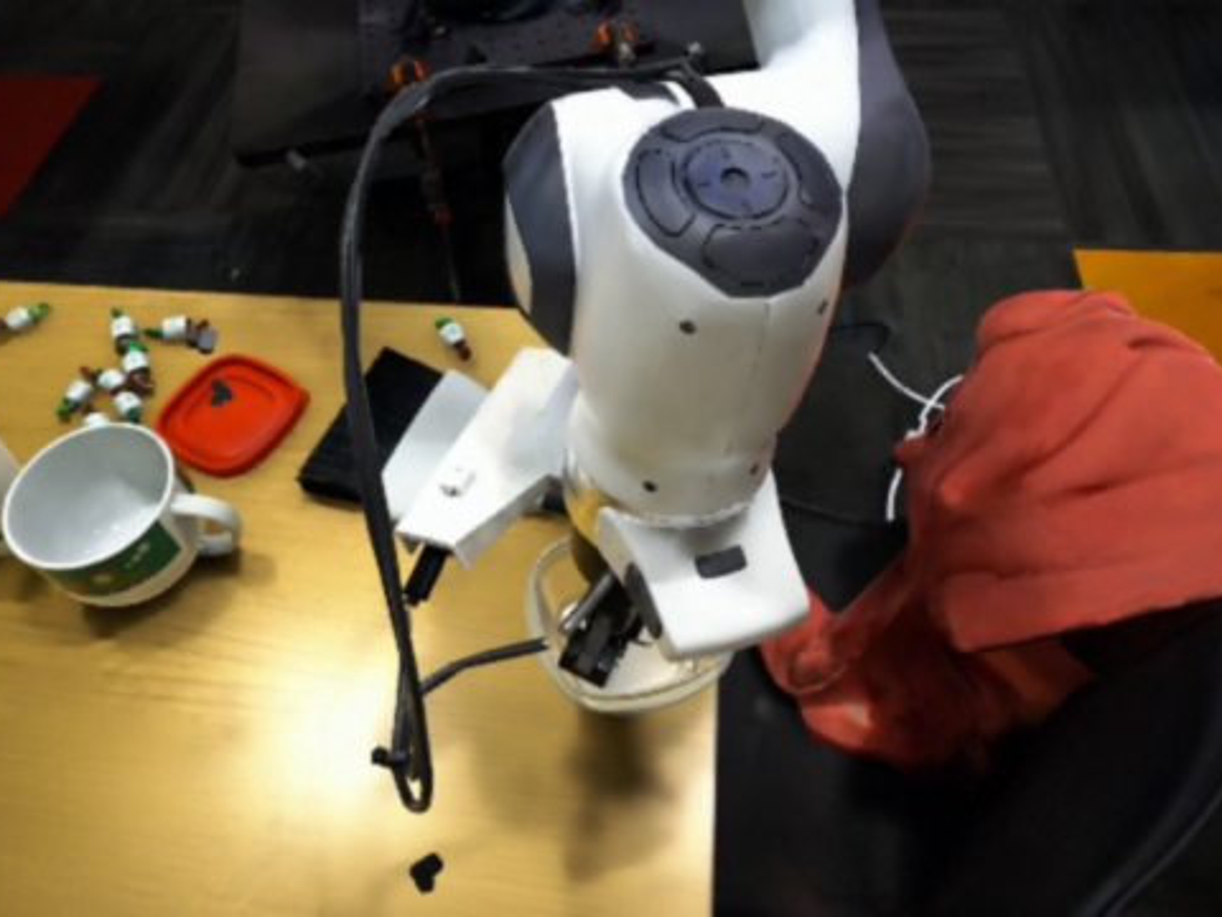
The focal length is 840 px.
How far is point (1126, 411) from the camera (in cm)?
52.2
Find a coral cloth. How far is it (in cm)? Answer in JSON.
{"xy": [920, 671], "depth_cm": 71.4}
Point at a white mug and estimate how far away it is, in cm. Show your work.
Position in the image: (95, 520)
Opposite edges: (41, 451), (175, 580)
Apparent size = √((175 - 41)² + (580 - 451)²) = 186 px
Physical size ≈ 13.5 cm
Distance = focal length · physical size / apparent size = 840 · 13.5 / 186 = 61.0 cm
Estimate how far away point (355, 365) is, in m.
0.257
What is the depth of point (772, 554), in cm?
34.7
